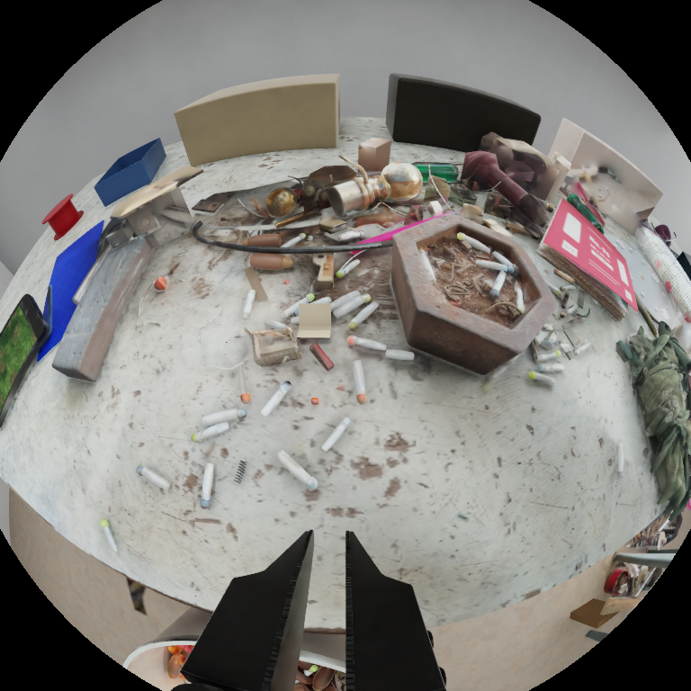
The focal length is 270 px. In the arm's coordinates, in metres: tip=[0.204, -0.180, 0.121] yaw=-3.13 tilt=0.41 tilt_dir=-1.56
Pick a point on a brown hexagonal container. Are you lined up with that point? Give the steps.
Brown hexagonal container: pixel (451, 331)
Where the gripper would land: (336, 512)
Error right in the picture ≈ 0.061 m
Error up in the picture ≈ 0.090 m
Picture right, in the arm's axes = (cos(yaw), sin(yaw)) = (cos(-3.13), sin(-3.13)) = (-1.000, -0.012)
Picture up, in the arm's axes = (-sin(yaw), cos(yaw)) = (0.012, -1.000)
Move = error right · picture right + error up · picture up = 0.061 · (-1.000, -0.012) + 0.090 · (0.012, -1.000) = (-0.060, -0.091) m
Goal = tip + move = (0.204, -0.180) + (-0.060, -0.091) = (0.144, -0.271) m
Length of the move = √((-0.060)² + (-0.091)²) = 0.109 m
Lined up (within 0.02 m)? 0.109 ≥ 0.02, so no
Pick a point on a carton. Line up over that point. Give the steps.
Carton: pixel (309, 116)
Where the gripper would land: (336, 512)
Error right in the picture ≈ -0.046 m
Error up in the picture ≈ 0.442 m
Picture right, in the arm's axes = (cos(yaw), sin(yaw)) = (cos(-3.13), sin(-3.13)) = (-1.000, -0.012)
Picture up, in the arm's axes = (-sin(yaw), cos(yaw)) = (0.012, -1.000)
Move = error right · picture right + error up · picture up = -0.046 · (-1.000, -0.012) + 0.442 · (0.012, -1.000) = (0.051, -0.441) m
Goal = tip + move = (0.204, -0.180) + (0.051, -0.441) = (0.255, -0.621) m
Length of the move = √(0.051² + (-0.441)²) = 0.444 m
Lined up before the move (within 0.02 m)? 0.444 ≥ 0.02, so no
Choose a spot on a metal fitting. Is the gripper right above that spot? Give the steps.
Metal fitting: pixel (345, 204)
Where the gripper would land: (336, 512)
Error right in the picture ≈ 0.005 m
Error up in the picture ≈ 0.229 m
Picture right, in the arm's axes = (cos(yaw), sin(yaw)) = (cos(-3.13), sin(-3.13)) = (-1.000, -0.012)
Picture up, in the arm's axes = (-sin(yaw), cos(yaw)) = (0.012, -1.000)
Move = error right · picture right + error up · picture up = 0.005 · (-1.000, -0.012) + 0.229 · (0.012, -1.000) = (-0.002, -0.229) m
Goal = tip + move = (0.204, -0.180) + (-0.002, -0.229) = (0.202, -0.409) m
Length of the move = √((-0.002)² + (-0.229)²) = 0.229 m
Lined up (within 0.02 m)? 0.229 ≥ 0.02, so no
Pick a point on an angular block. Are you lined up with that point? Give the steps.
Angular block: pixel (157, 212)
Where the gripper would land: (336, 512)
Error right in the picture ≈ -0.183 m
Error up in the picture ≈ 0.230 m
Picture right, in the arm's axes = (cos(yaw), sin(yaw)) = (cos(-3.13), sin(-3.13)) = (-1.000, -0.012)
Picture up, in the arm's axes = (-sin(yaw), cos(yaw)) = (0.012, -1.000)
Move = error right · picture right + error up · picture up = -0.183 · (-1.000, -0.012) + 0.230 · (0.012, -1.000) = (0.186, -0.228) m
Goal = tip + move = (0.204, -0.180) + (0.186, -0.228) = (0.390, -0.408) m
Length of the move = √(0.186² + (-0.228)²) = 0.294 m
Lined up (within 0.02 m)? 0.294 ≥ 0.02, so no
